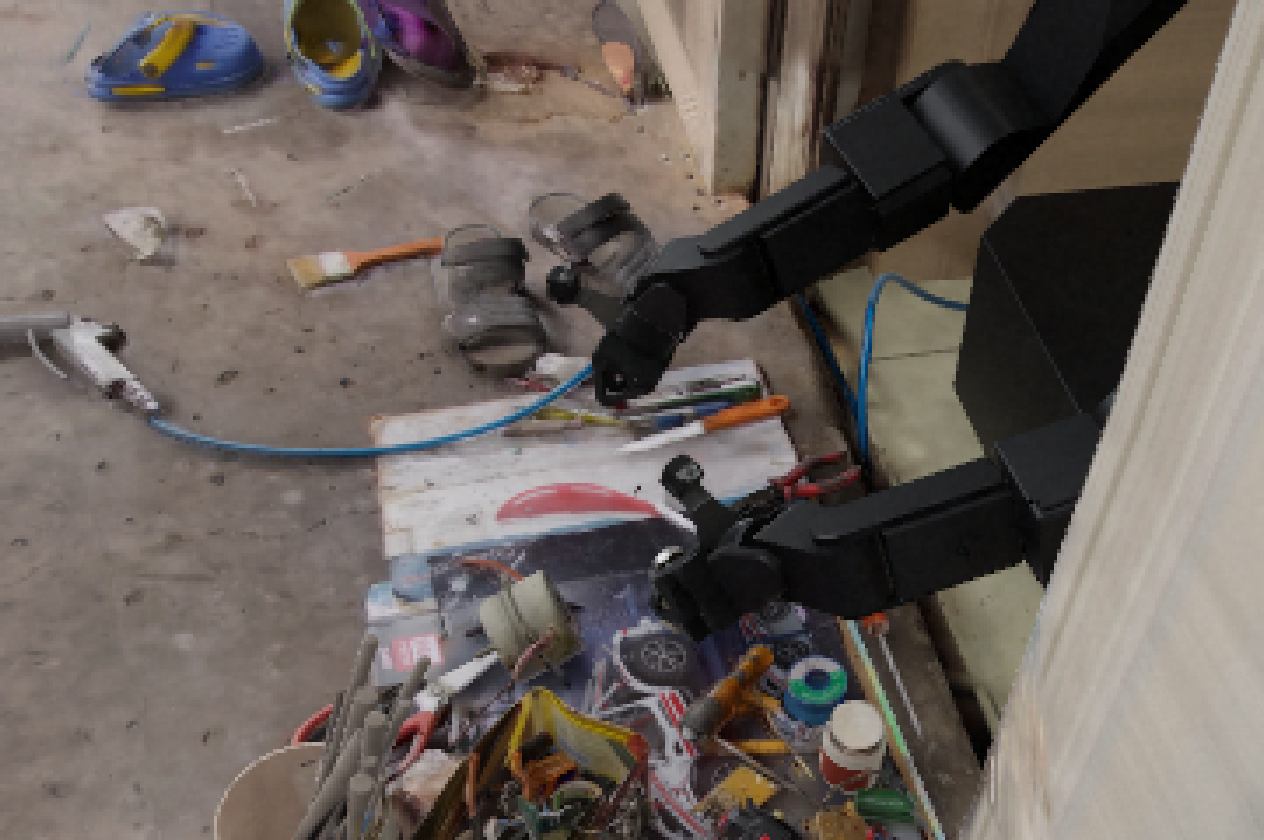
**Find the true width of the blue clog at (190, 47). Give it in meters. Digits only.**
0.1

**Measure longest side of the blue clog at (190, 47). Give it in meters. Digits only.**
0.2

**If I'm looking through this camera, how far away is the blue clog at (190, 47), in meters? Digits only.**
1.7

